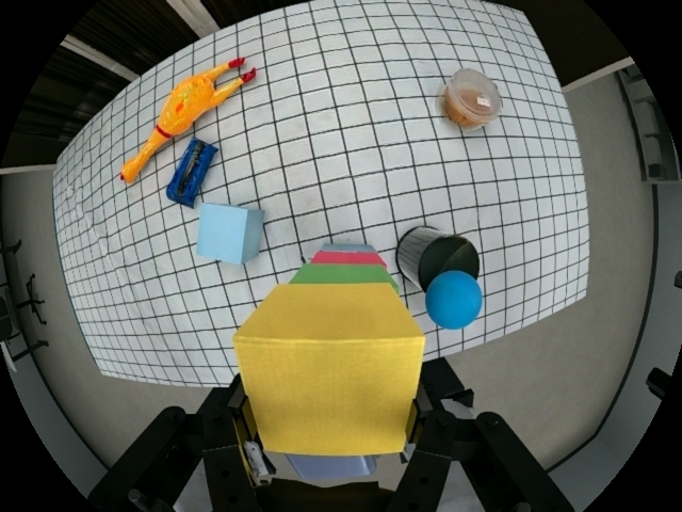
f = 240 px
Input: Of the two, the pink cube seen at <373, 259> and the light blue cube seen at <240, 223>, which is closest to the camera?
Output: The pink cube.
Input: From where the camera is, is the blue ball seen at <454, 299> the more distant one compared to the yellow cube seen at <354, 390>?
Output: Yes.
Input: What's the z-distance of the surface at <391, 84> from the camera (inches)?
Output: 12.2 in.
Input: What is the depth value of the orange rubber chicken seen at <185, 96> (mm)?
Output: 253 mm.
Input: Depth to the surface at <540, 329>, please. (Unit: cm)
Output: 117.6 cm.
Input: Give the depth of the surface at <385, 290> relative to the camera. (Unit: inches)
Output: 5.2 in.
